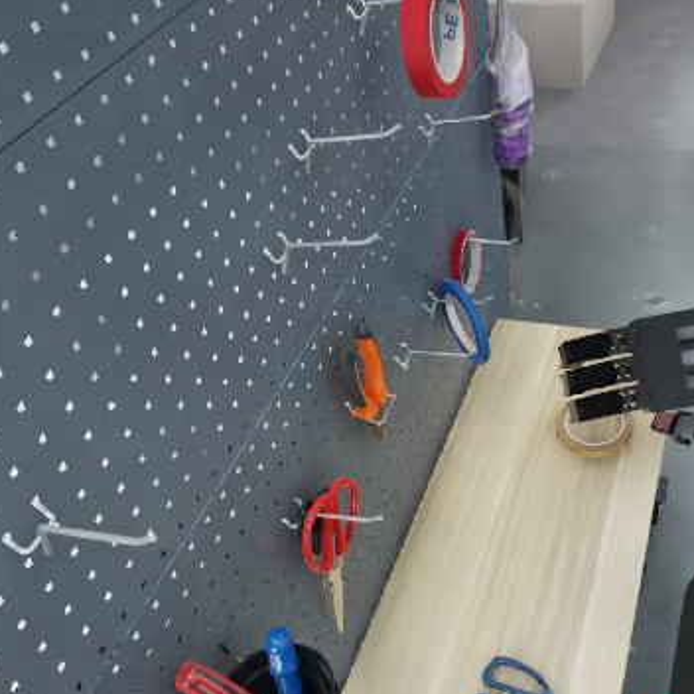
Operator: What's the range from the camera to the large red tape at <454, 22>?
Robot: 771 mm
Operator: How big is the depth gap between the red-handled scissors at <332, 572> and pixel <95, 241>?
Robot: 286 mm
Operator: depth of the purple umbrella at <505, 44>
Robot: 1064 mm
Operator: Distance of the blue tape at <466, 346> from the lens?
Robot: 1048 mm
